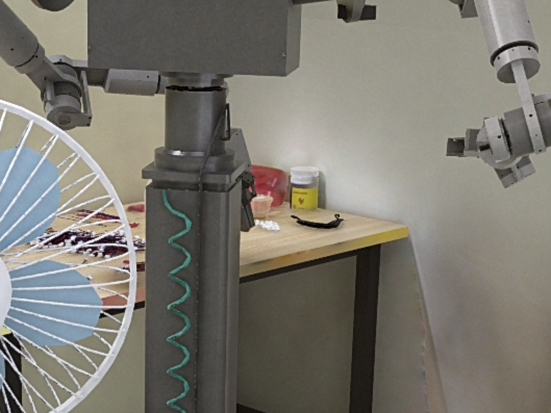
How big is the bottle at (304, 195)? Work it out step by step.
Physical size ~ 8.4 cm
Edge pixels: (304, 176), (304, 211)
Apparent size = 211 - 176 = 35 px
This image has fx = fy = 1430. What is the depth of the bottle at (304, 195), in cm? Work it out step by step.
Distance from the camera = focal length * physical size / apparent size = 1430 * 8.4 / 35 = 343.2 cm
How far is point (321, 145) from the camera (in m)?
3.509
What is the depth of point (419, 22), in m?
3.247
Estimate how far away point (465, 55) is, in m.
3.182
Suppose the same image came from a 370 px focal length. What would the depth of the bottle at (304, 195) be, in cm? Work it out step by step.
Distance from the camera = focal length * physical size / apparent size = 370 * 8.4 / 35 = 88.8 cm
